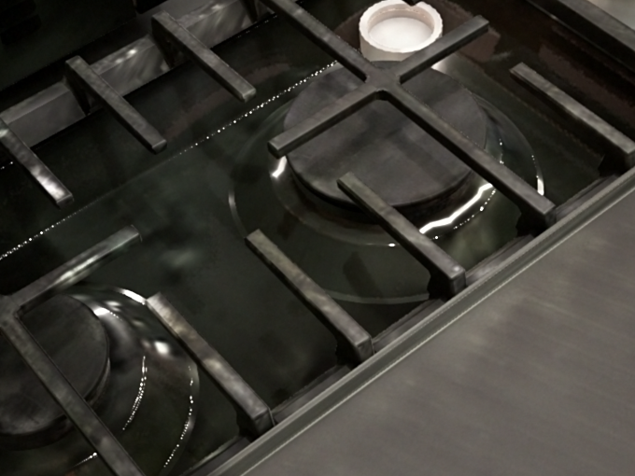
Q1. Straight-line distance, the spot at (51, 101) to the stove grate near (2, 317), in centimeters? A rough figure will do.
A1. 16 centimetres

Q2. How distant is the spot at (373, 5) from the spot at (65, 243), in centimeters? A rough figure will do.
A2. 24 centimetres

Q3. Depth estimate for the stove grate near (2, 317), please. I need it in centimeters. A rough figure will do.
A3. 51 centimetres

